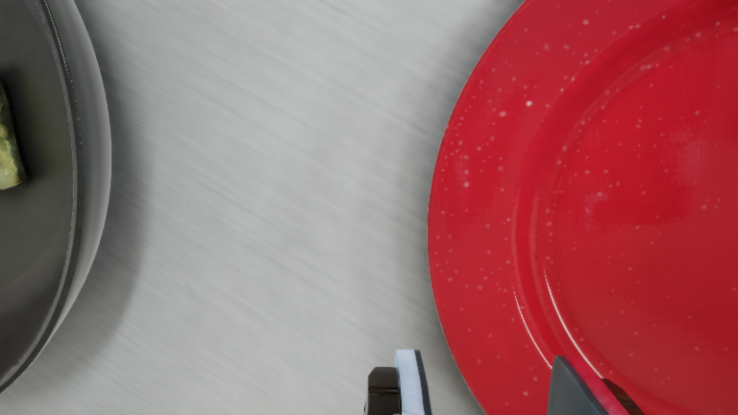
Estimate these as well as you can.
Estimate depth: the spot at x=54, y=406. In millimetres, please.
372
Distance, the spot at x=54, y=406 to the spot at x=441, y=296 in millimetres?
262
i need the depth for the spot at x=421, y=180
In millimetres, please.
274
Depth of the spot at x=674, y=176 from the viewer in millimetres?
240
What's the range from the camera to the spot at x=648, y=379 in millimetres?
261
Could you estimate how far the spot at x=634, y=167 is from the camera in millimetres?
244
